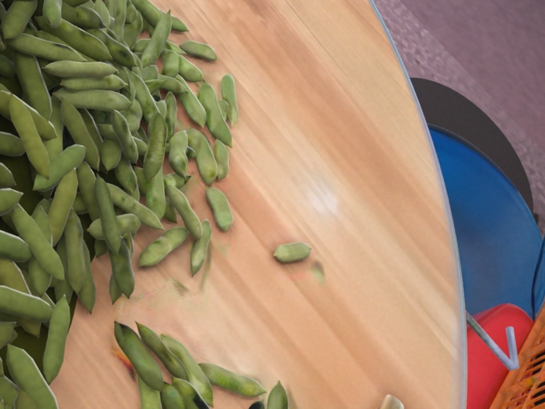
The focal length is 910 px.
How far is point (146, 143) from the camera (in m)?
0.592
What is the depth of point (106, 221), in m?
0.519
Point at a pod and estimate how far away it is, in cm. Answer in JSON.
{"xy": [219, 204], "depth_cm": 60.8}
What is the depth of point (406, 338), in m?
0.646
